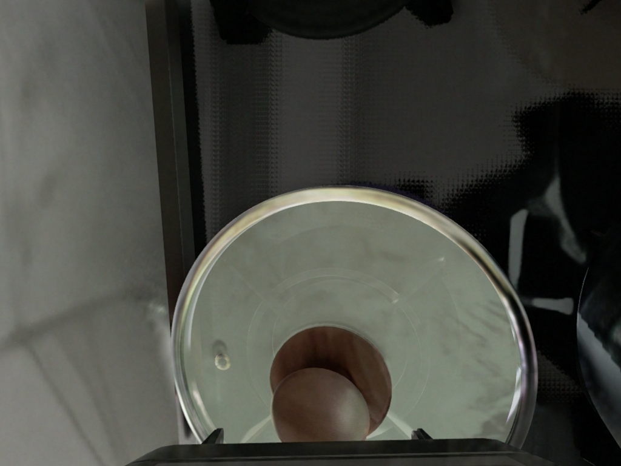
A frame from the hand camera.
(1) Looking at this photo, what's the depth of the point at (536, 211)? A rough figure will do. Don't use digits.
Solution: twenty-six centimetres
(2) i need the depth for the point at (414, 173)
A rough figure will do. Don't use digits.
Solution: twenty-seven centimetres
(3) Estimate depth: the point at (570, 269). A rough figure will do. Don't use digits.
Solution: twenty-six centimetres
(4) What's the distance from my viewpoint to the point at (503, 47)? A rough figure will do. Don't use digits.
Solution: twenty-six centimetres
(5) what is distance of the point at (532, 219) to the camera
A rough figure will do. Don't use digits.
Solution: twenty-six centimetres
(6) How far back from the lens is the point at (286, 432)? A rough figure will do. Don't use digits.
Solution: twenty centimetres
